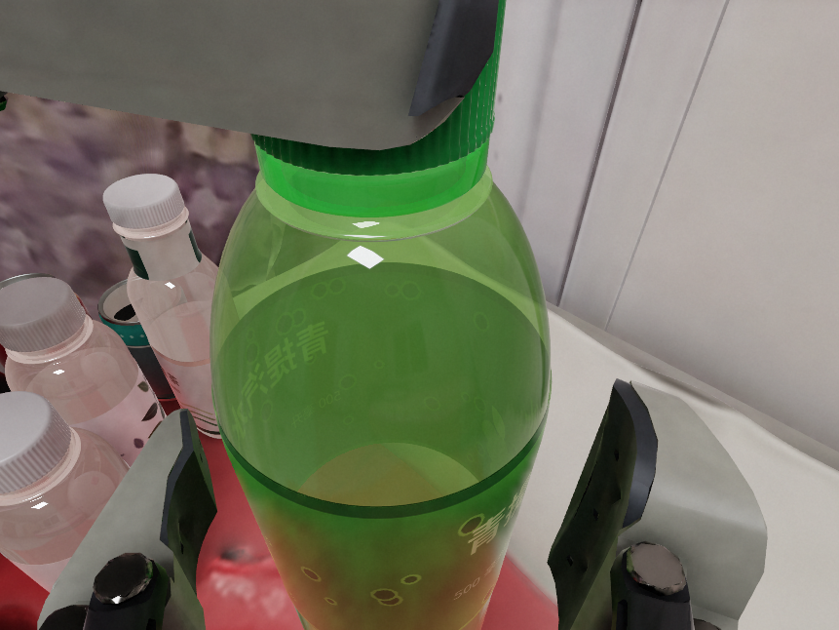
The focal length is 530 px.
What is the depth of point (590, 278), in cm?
55.3
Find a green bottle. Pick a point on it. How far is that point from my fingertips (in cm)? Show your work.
Where the fingertips would meet: at (392, 409), depth ≈ 13.0 cm
Green bottle: at (430, 277), depth ≈ 6.5 cm
Ahead = object depth − fingertip depth = 6.5 − 13.0 = -6.5 cm
Right of the fingertips ≈ 0.7 cm
Down from the fingertips ≈ -2.1 cm
Distance = √(ahead² + right² + down²) = √((-6.5)² + 0.7² + (-2.1)²) = 6.9 cm
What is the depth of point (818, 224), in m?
0.392
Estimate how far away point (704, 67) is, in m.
0.391
